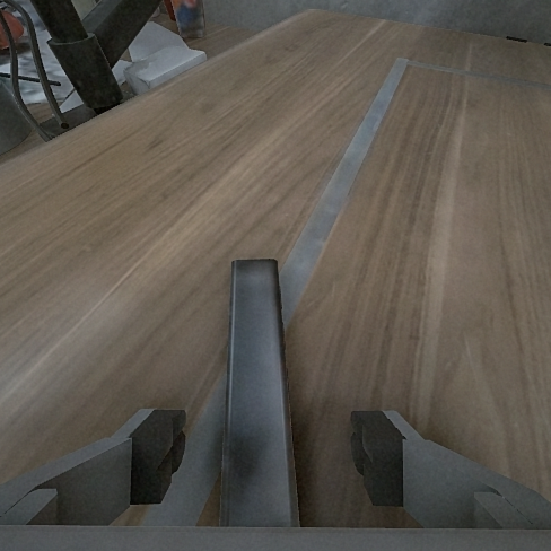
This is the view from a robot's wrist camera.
**Question:** Range to the surface at column 169, row 194?
**Answer:** 0.173 meters.

**Question:** How far does the camera sit from the grey usb adapter at column 256, row 460?
**Answer:** 0.085 meters.

**Question:** Would you say the surface at column 197, row 143 lies more than 0.09 meters from where the camera is?
**Answer:** Yes.

